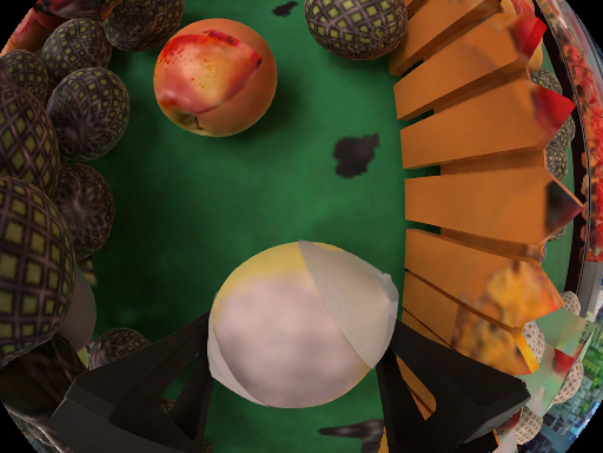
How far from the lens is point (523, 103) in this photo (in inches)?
2.40

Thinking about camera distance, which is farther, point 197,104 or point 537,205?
point 197,104

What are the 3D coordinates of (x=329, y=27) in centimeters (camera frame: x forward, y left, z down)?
(11.3, -1.7, -12.4)

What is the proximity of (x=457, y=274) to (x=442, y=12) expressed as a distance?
162 millimetres

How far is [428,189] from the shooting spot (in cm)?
14.4

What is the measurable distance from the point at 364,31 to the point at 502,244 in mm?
144

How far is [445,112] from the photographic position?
0.114m

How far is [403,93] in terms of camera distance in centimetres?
15.2

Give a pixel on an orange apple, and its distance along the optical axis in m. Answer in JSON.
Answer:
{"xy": [236, 92], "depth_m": 0.104}

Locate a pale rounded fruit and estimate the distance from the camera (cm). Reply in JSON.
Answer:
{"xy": [293, 353], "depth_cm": 6.7}

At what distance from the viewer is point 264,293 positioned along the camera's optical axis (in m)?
0.077

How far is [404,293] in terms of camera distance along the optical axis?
0.592 feet

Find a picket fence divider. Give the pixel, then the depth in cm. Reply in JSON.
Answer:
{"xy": [490, 102], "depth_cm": 7.9}

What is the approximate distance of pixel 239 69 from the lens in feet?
0.321

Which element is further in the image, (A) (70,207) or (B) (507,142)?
(A) (70,207)

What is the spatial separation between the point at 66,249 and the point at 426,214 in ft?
0.656

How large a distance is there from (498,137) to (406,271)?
0.417ft

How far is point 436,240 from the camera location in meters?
0.140

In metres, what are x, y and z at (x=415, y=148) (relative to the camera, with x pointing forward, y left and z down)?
(0.151, -0.081, -0.056)

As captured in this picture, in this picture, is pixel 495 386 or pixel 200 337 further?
pixel 200 337
